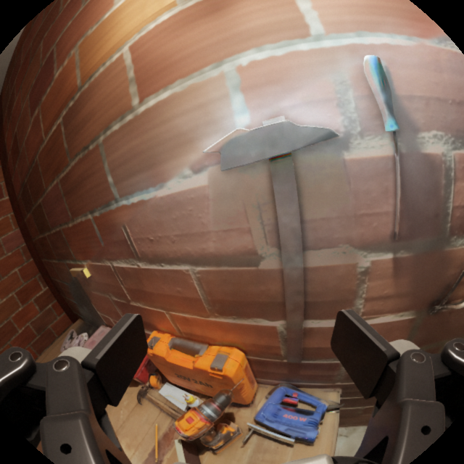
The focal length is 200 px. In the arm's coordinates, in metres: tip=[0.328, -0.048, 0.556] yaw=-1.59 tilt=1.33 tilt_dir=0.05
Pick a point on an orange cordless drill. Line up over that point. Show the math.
Orange cordless drill: pixel (197, 421)
Where the gripper would land: (288, 451)
Offset right in the picture ≈ -0.175 m
Offset up in the picture ≈ 0.061 m
Picture right, in the arm's axes = (cos(yaw), sin(yaw)) = (cos(-1.59), sin(-1.59)) = (-0.019, -1.000)
Picture up, in the arm's axes = (-sin(yaw), cos(yaw)) = (1.000, -0.019)
Move = offset right × picture right + offset up × picture up = -0.175 × (-0.019, -1.000) + 0.061 × (1.000, -0.019) = (0.064, 0.174) m
Target = tip + move = (0.328, -0.048) + (0.064, 0.174) = (0.392, 0.126) m
Length of the move = √(0.064² + 0.174²) = 0.185 m
Already lined up (within 0.02 m)? 0.185 ≥ 0.02, so no
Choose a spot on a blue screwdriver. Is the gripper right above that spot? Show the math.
Blue screwdriver: pixel (378, 77)
Where the gripper would land: (288, 451)
Offset right in the picture ≈ 0.197 m
Offset up in the picture ≈ 0.111 m
Picture right, in the arm's axes = (cos(yaw), sin(yaw)) = (cos(-1.59), sin(-1.59)) = (-0.019, -1.000)
Picture up, in the arm's axes = (-sin(yaw), cos(yaw)) = (1.000, -0.019)
Move = offset right × picture right + offset up × picture up = 0.197 × (-0.019, -1.000) + 0.111 × (1.000, -0.019) = (0.107, -0.199) m
Target = tip + move = (0.328, -0.048) + (0.107, -0.199) = (0.435, -0.247) m
Length of the move = √(0.107² + (-0.199)²) = 0.226 m
Lined up (within 0.02 m)? 0.226 ≥ 0.02, so no
